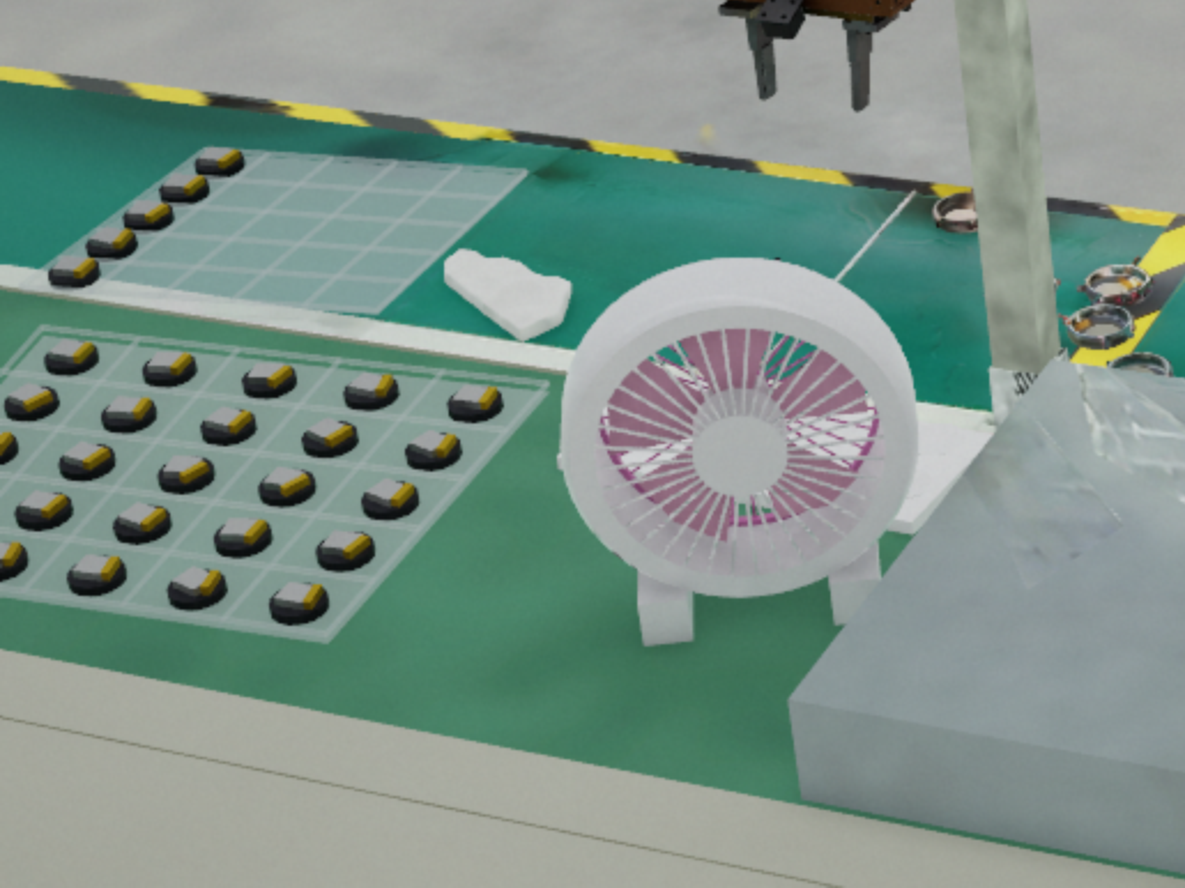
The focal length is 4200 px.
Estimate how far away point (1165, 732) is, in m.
2.45
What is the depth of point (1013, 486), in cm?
269.9
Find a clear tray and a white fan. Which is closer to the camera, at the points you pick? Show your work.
Clear tray: pixel (88, 435), depth ≈ 302.4 cm
White fan: pixel (778, 548), depth ≈ 273.1 cm
Depths: 273.1 < 302.4
Answer: white fan
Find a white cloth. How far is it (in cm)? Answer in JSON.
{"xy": [505, 302], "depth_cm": 311.0}
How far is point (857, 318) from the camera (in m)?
2.65
